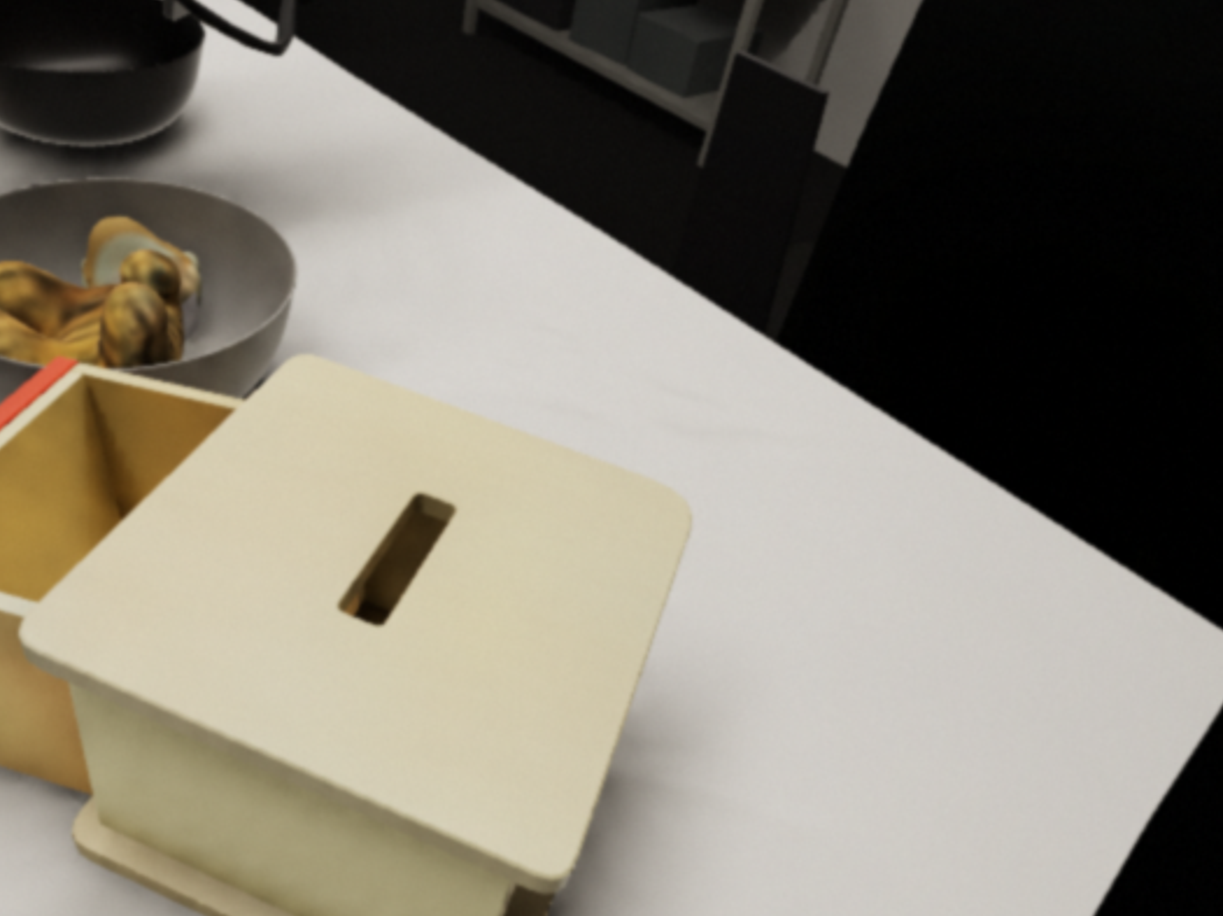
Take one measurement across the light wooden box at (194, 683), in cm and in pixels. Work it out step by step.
Physical size: about 18.2 cm
Endpoints: (105, 869), (347, 368)
Apparent size = sqrt((347 - 105)^2 + (869 - 368)^2) = 556 px
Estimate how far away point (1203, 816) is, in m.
0.871
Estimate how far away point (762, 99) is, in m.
1.057
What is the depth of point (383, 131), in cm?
77.8
